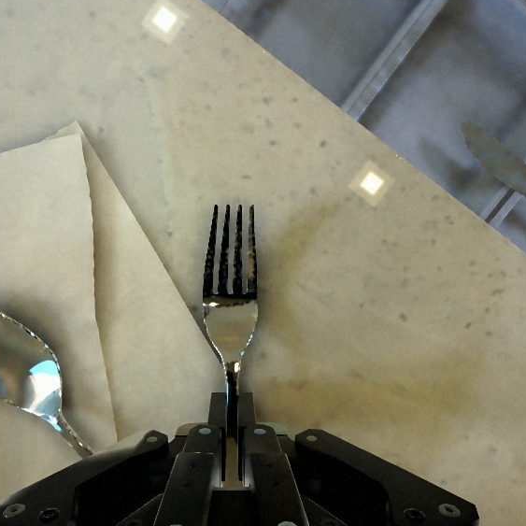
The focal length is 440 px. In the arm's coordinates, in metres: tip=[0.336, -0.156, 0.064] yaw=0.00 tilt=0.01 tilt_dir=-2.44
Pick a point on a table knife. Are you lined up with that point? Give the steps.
Table knife: pixel (512, 169)
Where the gripper would land: (232, 403)
Gap right in the picture ≈ 0.200 m
Gap up in the picture ≈ 0.127 m
Picture right, in the arm's axes = (cos(yaw), sin(yaw)) = (cos(0.00), sin(0.00)) = (1.000, 0.000)
Picture up, in the arm's axes = (-sin(yaw), cos(yaw)) = (0.000, 1.000)
Move = gap right × picture right + gap up × picture up = 0.200 × (1.000, 0.000) + 0.127 × (0.000, 1.000) = (0.200, 0.127) m
Target = tip + move = (0.336, -0.156) + (0.200, 0.127) = (0.536, -0.029) m
Distance to move = √(0.200² + 0.127²) = 0.237 m
Lined up (within 0.02 m)? 0.237 ≥ 0.02, so no
